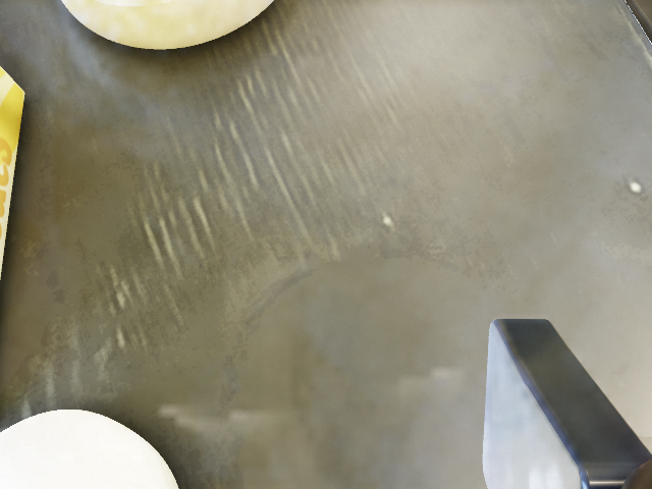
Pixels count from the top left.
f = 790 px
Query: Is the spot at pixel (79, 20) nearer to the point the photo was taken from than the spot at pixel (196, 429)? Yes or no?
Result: No
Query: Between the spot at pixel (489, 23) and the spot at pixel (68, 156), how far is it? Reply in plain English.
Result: I'd say 14.3 cm.
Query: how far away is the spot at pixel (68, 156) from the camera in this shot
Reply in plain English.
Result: Around 25.5 cm.
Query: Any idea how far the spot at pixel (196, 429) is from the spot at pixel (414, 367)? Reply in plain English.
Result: 6.4 cm
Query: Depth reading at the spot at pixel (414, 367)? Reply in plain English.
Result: It's about 22.2 cm away.
